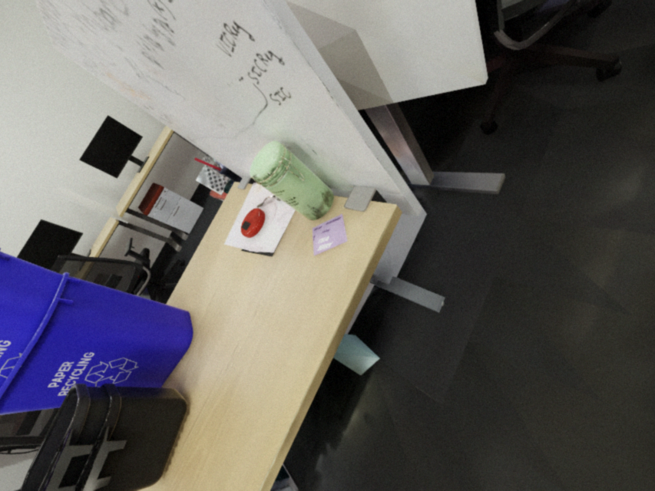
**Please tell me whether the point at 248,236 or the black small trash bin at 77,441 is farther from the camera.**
Looks like the point at 248,236.

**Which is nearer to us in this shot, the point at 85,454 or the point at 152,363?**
the point at 85,454

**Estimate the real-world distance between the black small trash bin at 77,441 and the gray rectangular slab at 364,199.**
~0.67 metres

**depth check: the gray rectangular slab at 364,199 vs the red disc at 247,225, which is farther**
The more distant is the red disc.

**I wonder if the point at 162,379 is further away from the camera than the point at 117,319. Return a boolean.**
True

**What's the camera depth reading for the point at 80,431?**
Close to 0.42 metres.

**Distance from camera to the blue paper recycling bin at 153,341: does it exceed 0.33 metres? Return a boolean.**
True

